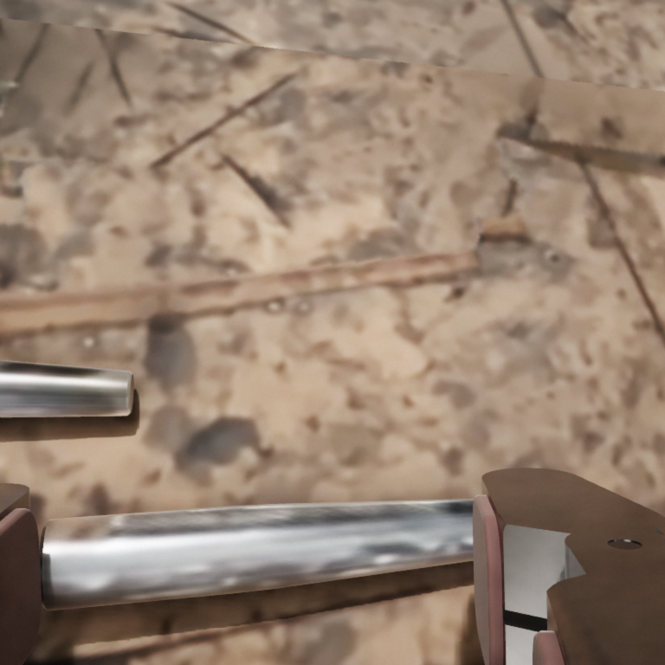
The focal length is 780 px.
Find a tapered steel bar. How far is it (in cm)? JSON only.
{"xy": [216, 541], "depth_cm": 18.3}
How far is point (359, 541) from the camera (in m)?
0.19
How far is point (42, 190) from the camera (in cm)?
23.3
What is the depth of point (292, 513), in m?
0.19
